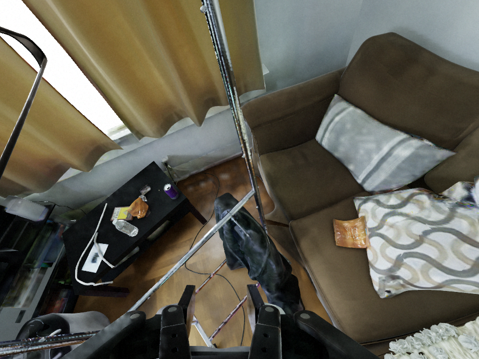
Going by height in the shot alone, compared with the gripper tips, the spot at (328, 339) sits lower.
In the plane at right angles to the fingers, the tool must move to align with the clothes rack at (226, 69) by 9 millimeters to the right and 337 millimeters up.
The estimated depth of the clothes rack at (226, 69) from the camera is 362 millimeters.
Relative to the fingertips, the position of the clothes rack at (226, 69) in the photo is higher.
